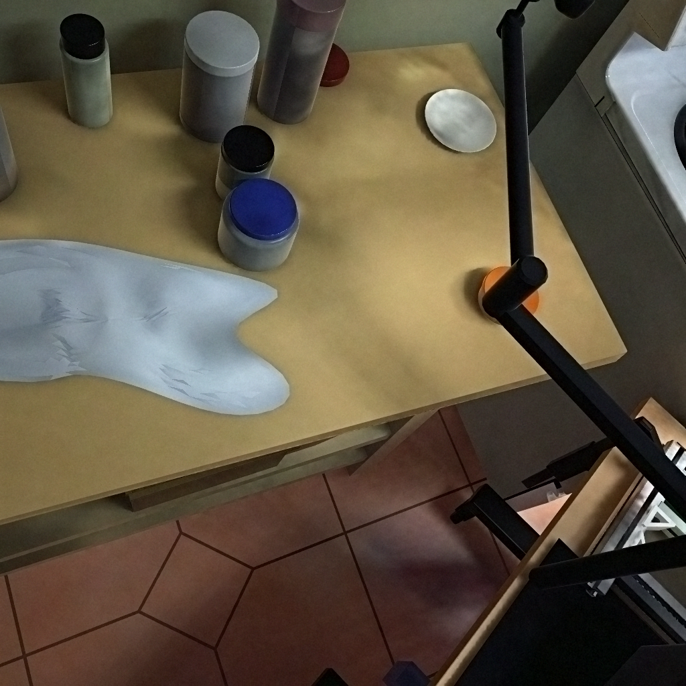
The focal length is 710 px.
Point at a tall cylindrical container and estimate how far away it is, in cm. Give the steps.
Position in the image: (293, 49)
Edges: (266, 52), (325, 64)
Apparent size = sqrt((325 - 266)**2 + (64 - 52)**2) = 60 px
Physical size ~ 7.3 cm
Depth = focal length * physical size / apparent size = 710 * 7.3 / 60 = 86.4 cm
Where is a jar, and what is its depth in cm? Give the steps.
Position in the image: (207, 83)
Edges: (215, 143), (223, 11)
Apparent size = sqrt((223 - 215)**2 + (143 - 11)**2) = 132 px
Physical size ~ 15.6 cm
Depth = focal length * physical size / apparent size = 710 * 15.6 / 132 = 83.9 cm
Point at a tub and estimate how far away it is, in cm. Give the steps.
Position in the image: (256, 227)
Edges: (250, 271), (267, 178)
Apparent size = sqrt((267 - 250)**2 + (271 - 178)**2) = 95 px
Physical size ~ 10.9 cm
Depth = focal length * physical size / apparent size = 710 * 10.9 / 95 = 81.5 cm
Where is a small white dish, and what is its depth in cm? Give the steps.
Position in the image: (467, 119)
Edges: (428, 99), (492, 141)
Apparent size = sqrt((492 - 428)**2 + (141 - 99)**2) = 77 px
Physical size ~ 10.8 cm
Depth = focal length * physical size / apparent size = 710 * 10.8 / 77 = 99.6 cm
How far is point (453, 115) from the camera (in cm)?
102.9
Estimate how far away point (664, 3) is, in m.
1.004
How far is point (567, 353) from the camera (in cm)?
68.8
